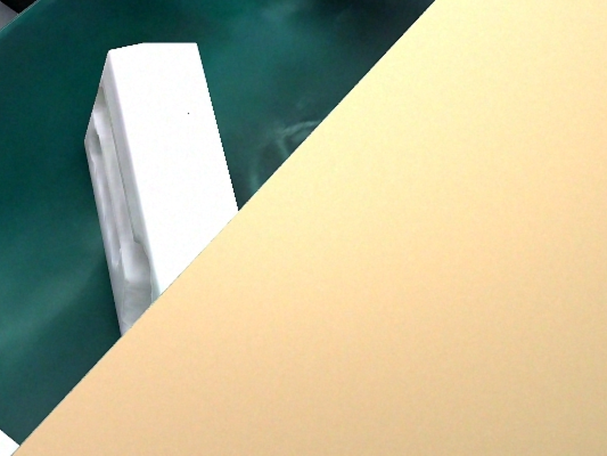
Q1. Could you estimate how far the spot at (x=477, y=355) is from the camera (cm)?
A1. Seen from the camera, the spot at (x=477, y=355) lies at a depth of 33.5 cm.

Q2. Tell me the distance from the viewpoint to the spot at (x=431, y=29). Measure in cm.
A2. The depth of the spot at (x=431, y=29) is 38.9 cm.

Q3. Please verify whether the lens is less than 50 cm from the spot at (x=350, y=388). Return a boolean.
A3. true

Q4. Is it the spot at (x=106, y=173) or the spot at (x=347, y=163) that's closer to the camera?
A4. Depth-wise, of the spot at (x=106, y=173) and the spot at (x=347, y=163), the nearer is the spot at (x=347, y=163).

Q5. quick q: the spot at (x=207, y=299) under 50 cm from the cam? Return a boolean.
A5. true

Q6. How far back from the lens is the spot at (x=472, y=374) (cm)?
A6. In this image, the depth of the spot at (x=472, y=374) is roughly 33.2 cm.

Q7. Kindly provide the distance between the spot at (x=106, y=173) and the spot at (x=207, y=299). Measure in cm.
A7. Taking depth into account, the spot at (x=106, y=173) and the spot at (x=207, y=299) are 56.2 cm apart.

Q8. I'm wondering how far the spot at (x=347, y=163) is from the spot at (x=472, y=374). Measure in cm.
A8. In the real scene, the spot at (x=472, y=374) and the spot at (x=347, y=163) are separated by 6.2 cm, point to point.

